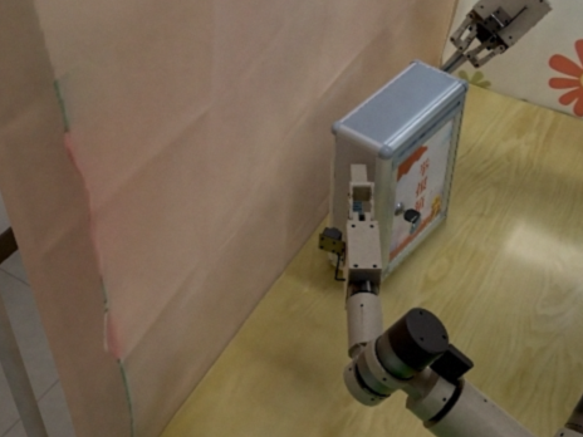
Q: Estimate depth: the point at 316,342.
A: 1.31 m
Q: Quick one: depth of the point at 455,63?
A: 1.32 m
Q: Find the distance between the point at 406,309 and the camera.
A: 1.35 m
Q: Report the depth value at the point at 334,420.
A: 1.22 m
